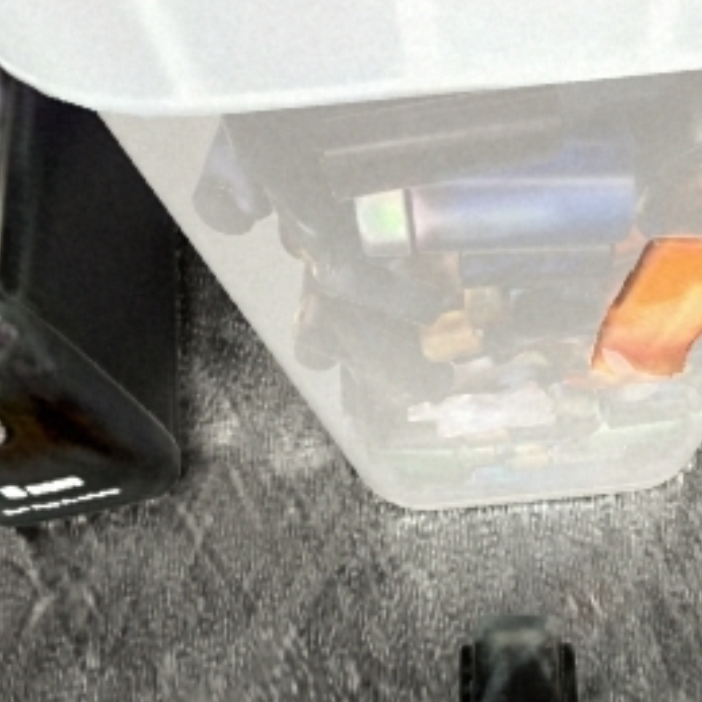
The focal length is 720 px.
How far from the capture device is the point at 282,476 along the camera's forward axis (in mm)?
314

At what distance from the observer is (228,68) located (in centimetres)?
11.9

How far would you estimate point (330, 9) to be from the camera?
112 mm

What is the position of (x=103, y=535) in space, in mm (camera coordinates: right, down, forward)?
(-98, 81, 315)

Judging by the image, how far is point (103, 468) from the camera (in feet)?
0.949

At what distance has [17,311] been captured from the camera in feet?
0.836

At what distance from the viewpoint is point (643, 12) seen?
107 millimetres

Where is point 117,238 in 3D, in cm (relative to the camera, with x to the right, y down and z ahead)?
(-8.7, -3.6, 33.8)

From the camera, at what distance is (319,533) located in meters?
0.295

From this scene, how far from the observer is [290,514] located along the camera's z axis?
30.3 centimetres

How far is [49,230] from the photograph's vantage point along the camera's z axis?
29.0 cm

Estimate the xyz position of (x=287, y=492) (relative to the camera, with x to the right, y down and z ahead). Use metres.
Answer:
(-0.025, 0.063, 0.309)
